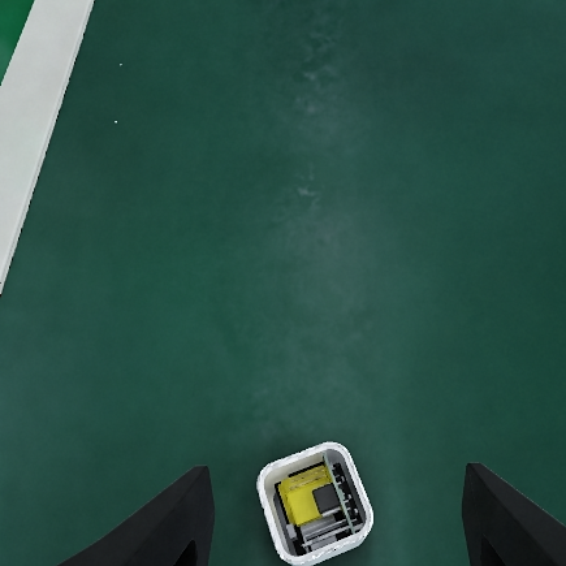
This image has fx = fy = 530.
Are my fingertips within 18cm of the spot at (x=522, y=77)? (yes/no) no
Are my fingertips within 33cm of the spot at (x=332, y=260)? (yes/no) yes
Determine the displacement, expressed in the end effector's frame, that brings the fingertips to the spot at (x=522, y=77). 12.1cm to the right / 7.8cm up / 29.2cm forward
